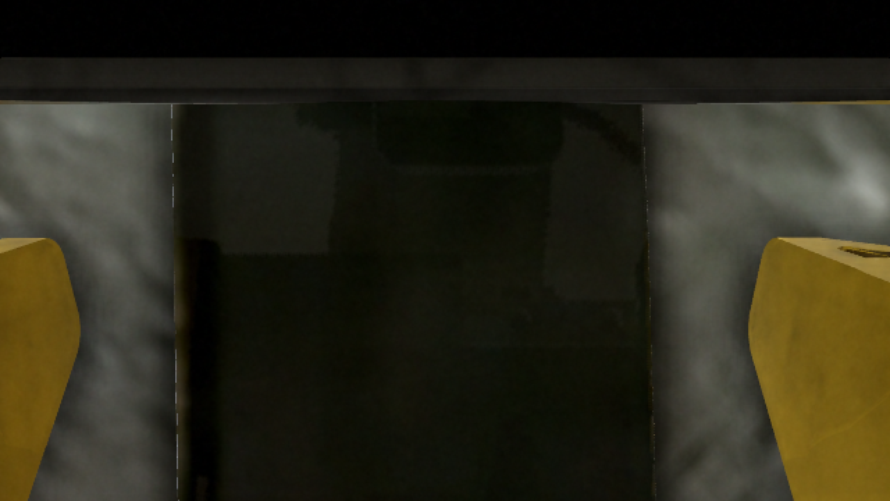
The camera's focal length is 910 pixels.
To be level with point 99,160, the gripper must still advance 1.4 centimetres.
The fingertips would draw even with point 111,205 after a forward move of 1.1 centimetres.
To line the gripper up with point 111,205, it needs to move 3.8 centimetres left.
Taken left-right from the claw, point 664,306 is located 3.1 centimetres right.
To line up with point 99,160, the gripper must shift left.
